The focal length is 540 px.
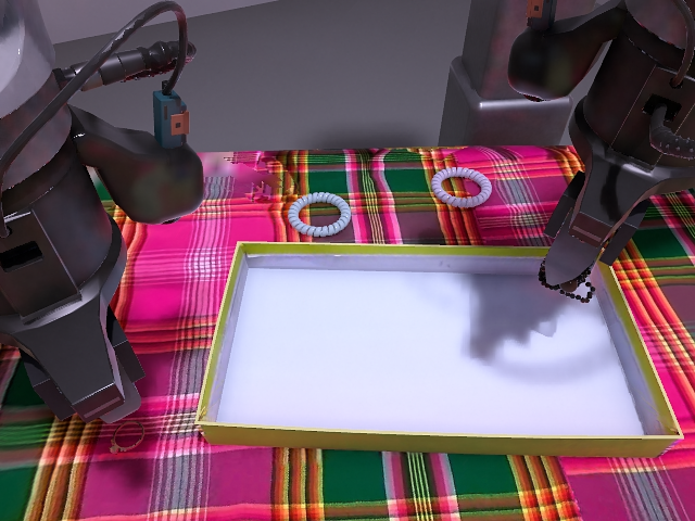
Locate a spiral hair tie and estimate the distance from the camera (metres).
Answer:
(328, 198), 0.495 metres

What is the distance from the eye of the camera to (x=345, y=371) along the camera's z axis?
37.9cm

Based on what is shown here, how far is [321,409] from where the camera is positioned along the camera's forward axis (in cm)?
36.0

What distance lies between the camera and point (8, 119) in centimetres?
16.0

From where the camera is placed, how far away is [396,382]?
37.4 cm

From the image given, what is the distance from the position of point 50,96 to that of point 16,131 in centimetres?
2.0

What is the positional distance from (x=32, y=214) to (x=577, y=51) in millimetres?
245

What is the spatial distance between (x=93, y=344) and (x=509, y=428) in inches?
10.31

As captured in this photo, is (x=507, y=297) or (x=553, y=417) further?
(x=507, y=297)

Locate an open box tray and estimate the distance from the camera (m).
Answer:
(527, 380), 0.375 m

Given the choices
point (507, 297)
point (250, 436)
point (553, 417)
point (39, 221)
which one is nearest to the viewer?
point (39, 221)

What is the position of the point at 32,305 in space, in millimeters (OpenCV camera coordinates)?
(-117, 17, 200)

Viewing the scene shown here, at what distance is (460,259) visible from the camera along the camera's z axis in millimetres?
430

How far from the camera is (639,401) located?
1.181ft

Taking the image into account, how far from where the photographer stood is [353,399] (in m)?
0.365

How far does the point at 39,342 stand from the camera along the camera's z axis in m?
0.201

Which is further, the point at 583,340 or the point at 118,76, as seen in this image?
the point at 583,340

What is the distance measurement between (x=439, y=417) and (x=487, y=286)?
0.123 meters

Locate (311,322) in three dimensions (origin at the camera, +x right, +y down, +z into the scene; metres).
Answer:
(-0.027, 0.047, 0.407)
